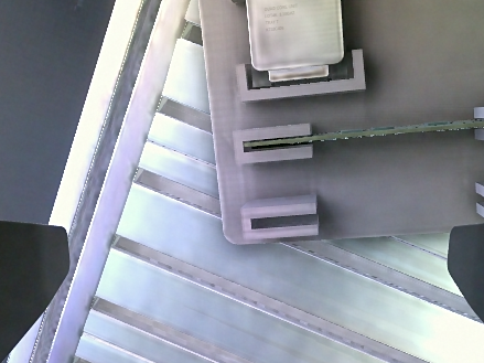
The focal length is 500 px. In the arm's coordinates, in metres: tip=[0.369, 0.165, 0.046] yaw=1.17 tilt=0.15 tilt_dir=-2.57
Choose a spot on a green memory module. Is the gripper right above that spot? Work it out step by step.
Green memory module: pixel (415, 128)
Going straight down, the gripper lands at: (291, 173)
Gap right in the picture ≈ 0.053 m
Gap up in the picture ≈ 0.024 m
Picture right, in the arm's axes = (cos(yaw), sin(yaw)) = (cos(1.17), sin(1.17)) = (0.390, 0.921)
Picture up, in the arm's axes = (-sin(yaw), cos(yaw)) = (-0.921, 0.390)
Move = gap right × picture right + gap up × picture up = 0.053 × (0.390, 0.921) + 0.024 × (-0.921, 0.390) = (-0.001, 0.058) m
Target = tip + move = (0.369, 0.165) + (-0.001, 0.058) = (0.368, 0.223) m
Distance to move = √((-0.001)² + 0.058²) = 0.058 m
Lined up (within 0.02 m)? 0.058 ≥ 0.02, so no
